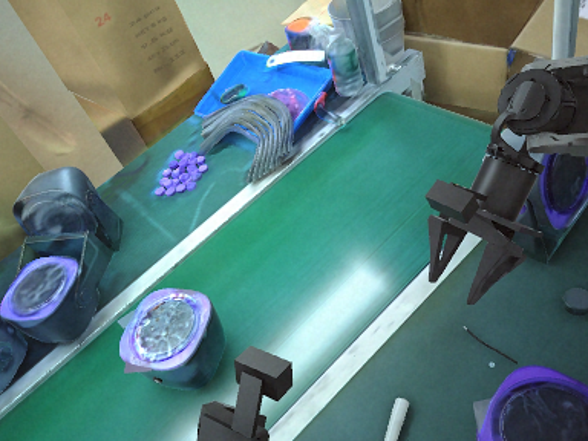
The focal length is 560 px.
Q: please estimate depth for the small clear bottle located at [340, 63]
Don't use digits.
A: One thousand two hundred forty-eight millimetres
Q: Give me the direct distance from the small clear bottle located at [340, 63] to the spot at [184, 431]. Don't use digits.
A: Eight hundred twenty-eight millimetres
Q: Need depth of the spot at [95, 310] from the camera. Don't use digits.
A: One thousand eighty-four millimetres
